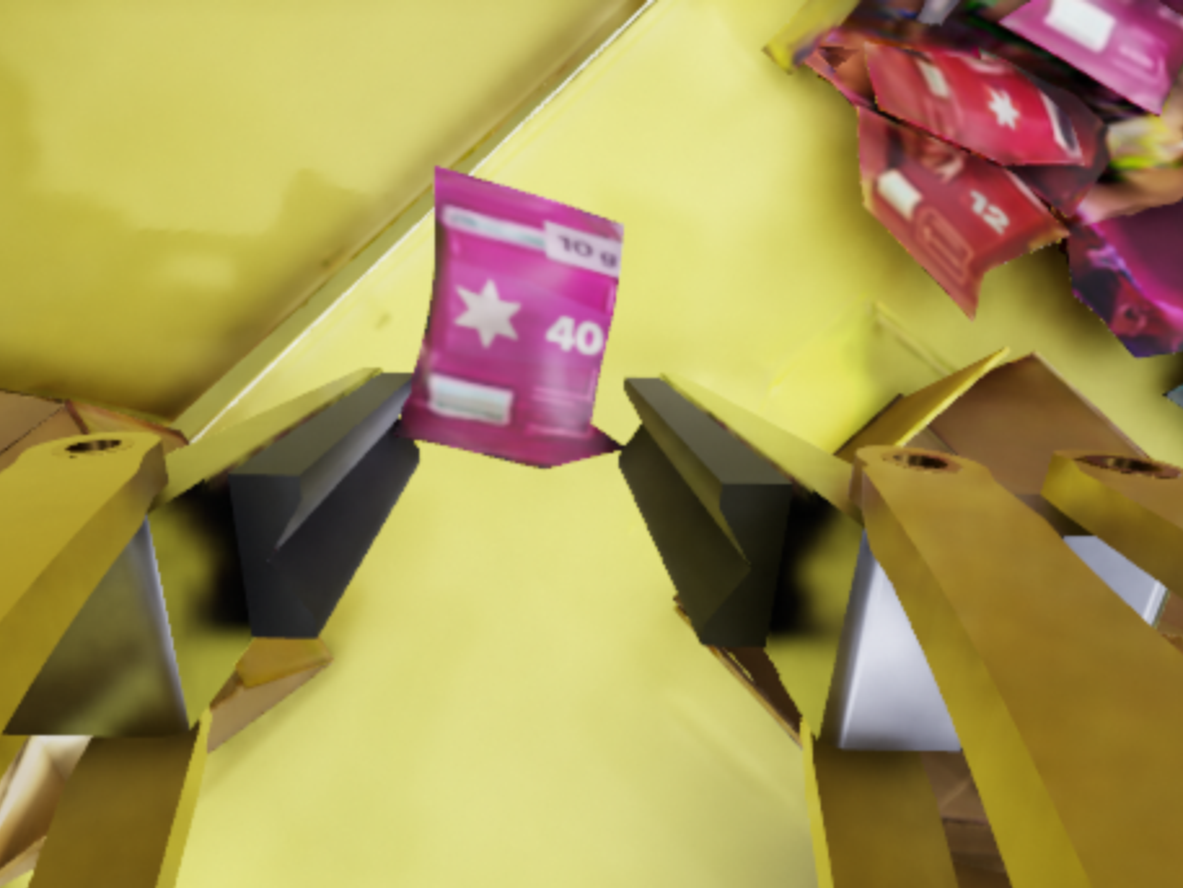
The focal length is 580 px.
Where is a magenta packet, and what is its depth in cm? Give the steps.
Location: (519, 293)
Endpoints: (506, 460), (545, 197)
Span in pixels = √((545 - 506)² + (460 - 197)²) = 266 px
Physical span ≈ 5.7 cm
Depth = focal length × physical span / span in pixels = 580 × 5.7 / 266 = 12.4 cm
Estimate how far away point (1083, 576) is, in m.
0.03
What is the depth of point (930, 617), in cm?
3.1
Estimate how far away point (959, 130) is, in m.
0.17
